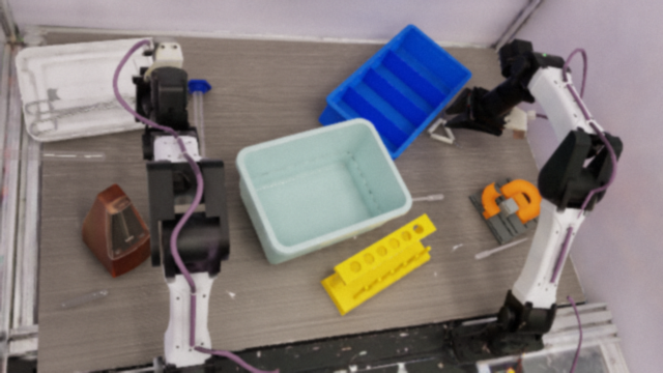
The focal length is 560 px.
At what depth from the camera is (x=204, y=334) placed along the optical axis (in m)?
0.772

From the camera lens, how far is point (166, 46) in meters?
0.949

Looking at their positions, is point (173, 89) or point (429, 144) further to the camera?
point (429, 144)

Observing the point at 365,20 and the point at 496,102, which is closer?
the point at 496,102

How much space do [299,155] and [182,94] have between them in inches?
12.14

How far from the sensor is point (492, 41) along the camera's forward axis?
5.139 ft

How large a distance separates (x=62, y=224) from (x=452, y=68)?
3.022 ft

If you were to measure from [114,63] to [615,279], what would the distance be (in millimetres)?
1177

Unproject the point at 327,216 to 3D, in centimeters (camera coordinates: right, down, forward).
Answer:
(-0.7, 6.1, 115.6)

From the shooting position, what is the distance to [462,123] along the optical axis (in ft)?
4.055

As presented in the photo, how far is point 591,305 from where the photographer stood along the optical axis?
1245mm

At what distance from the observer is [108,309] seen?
3.170 feet

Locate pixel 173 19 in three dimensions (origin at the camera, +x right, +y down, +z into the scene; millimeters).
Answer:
(-355, -376, 1260)

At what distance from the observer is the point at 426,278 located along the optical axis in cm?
116.2

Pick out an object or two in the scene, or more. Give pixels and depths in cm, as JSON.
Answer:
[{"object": "yellow test tube rack", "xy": [350, 292], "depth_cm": 108.6}, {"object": "pale green plastic tub", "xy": [307, 205], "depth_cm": 115.4}, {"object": "blue divided box", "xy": [415, 79], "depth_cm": 133.9}, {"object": "white plastic tray", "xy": [80, 81], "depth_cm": 113.9}]

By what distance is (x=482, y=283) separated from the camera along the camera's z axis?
119.3cm

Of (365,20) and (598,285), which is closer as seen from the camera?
(598,285)

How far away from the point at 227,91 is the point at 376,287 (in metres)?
0.530
